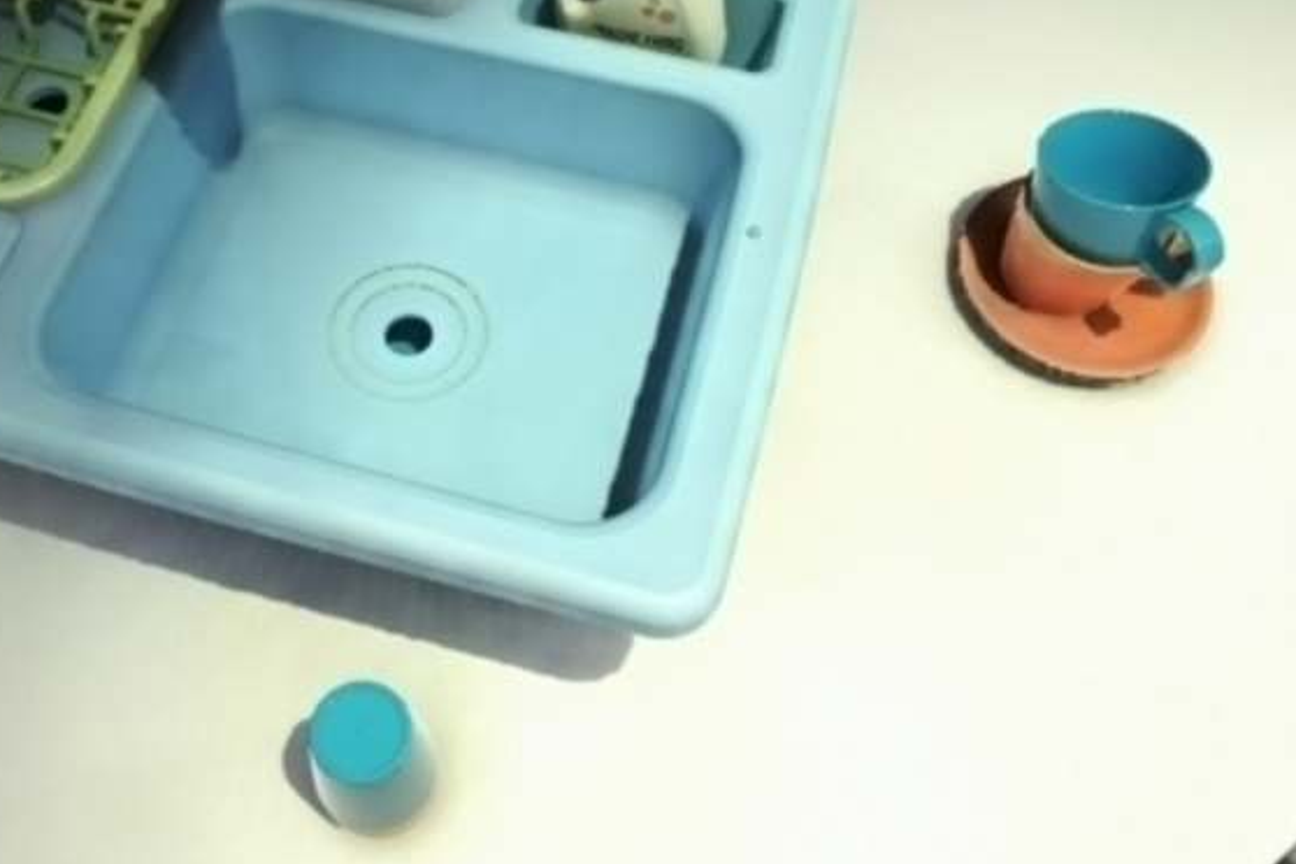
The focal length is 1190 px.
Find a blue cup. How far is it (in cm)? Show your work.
Position in the image: (1129, 161)
Opposite edges: (1108, 266), (1158, 118)
Apparent size = sqrt((1158 - 1108)^2 + (266 - 118)^2) = 156 px
Actual size: about 6.0 cm
Distance = focal length * actual size / apparent size = 1190 * 6.0 / 156 = 45.8 cm
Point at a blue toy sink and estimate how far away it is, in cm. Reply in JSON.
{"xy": [240, 270], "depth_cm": 44.9}
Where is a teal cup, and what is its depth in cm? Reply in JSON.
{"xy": [398, 765], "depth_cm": 34.1}
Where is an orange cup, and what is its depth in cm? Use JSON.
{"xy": [1069, 279], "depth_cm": 44.8}
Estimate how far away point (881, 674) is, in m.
0.420
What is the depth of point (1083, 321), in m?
0.477
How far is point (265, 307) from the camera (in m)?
0.443
